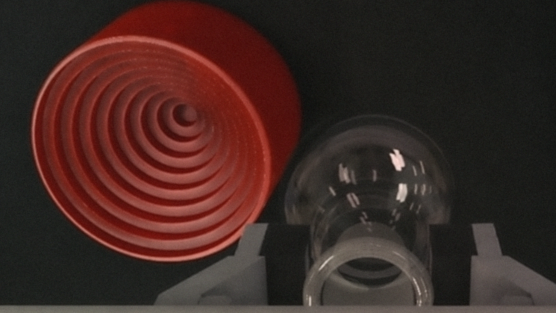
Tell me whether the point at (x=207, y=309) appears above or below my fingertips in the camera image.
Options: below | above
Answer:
below
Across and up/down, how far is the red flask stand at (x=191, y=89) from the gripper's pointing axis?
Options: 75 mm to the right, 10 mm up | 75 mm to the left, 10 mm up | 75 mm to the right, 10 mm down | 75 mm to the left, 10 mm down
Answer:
75 mm to the left, 10 mm down
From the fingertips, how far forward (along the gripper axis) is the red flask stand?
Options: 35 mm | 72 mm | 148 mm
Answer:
148 mm
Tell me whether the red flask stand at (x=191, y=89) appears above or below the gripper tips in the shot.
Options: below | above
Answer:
above
